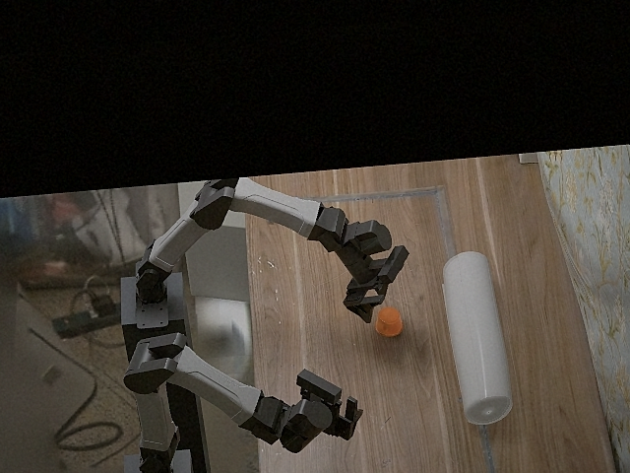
Compute the depth of the white cylinder at (x=472, y=288) in camera coordinates. Answer in cm. Round it.
=> 428 cm.
Distance from the point at (x=45, y=30) to the white cylinder at (x=472, y=288), in cm? Round it.
=> 180 cm.
Which is nearer in depth, the point at (x=419, y=70) or the orange cup at (x=393, y=321)?
=> The point at (x=419, y=70).
Which is closer: the point at (x=373, y=227), the point at (x=192, y=71)?
=> The point at (x=192, y=71).
If you stretched a string from the point at (x=363, y=350) straight to the orange cup at (x=393, y=321), how long would it be, in cm? Round it.
=> 9 cm.
Compute the norm of the vector from the point at (x=192, y=71) to the point at (x=394, y=433). Answer in cm. Round it.
=> 171 cm.
